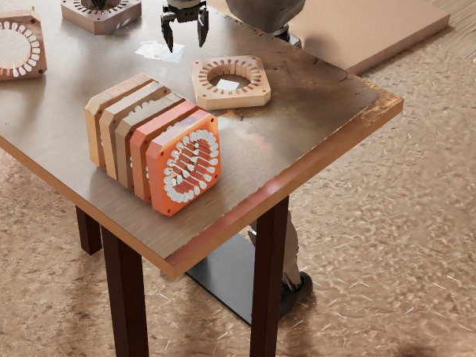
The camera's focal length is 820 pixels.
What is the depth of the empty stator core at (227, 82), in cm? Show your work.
Physical size ≈ 13.1 cm
Edge pixels: (193, 85), (267, 79)
Size in the image = sqrt((267 - 193)^2 + (85 - 79)^2) = 74 px
Distance = focal length * physical size / size in the image = 820 * 13.1 / 74 = 145.2 cm
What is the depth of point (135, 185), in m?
1.224
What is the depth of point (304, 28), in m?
3.114
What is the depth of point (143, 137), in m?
1.163
